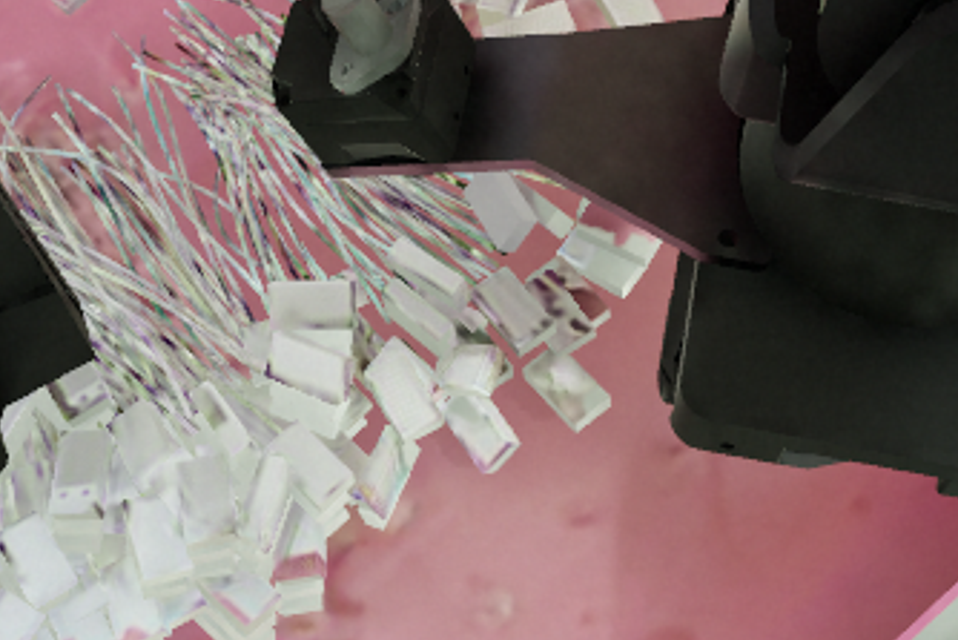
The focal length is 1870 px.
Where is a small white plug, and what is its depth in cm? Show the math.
Pixel: (319, 311)
Edge pixels: (270, 307), (355, 304)
Size in pixels = sqrt((355 - 270)**2 + (307 - 304)**2) = 85 px
Physical size ~ 2.1 cm
Depth = focal length * physical size / size in pixels = 1870 * 2.1 / 85 = 46.2 cm
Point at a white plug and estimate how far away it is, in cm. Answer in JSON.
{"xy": [494, 187], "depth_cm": 45.7}
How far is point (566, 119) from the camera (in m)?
0.310
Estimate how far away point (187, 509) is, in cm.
42.9
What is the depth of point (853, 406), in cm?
29.9
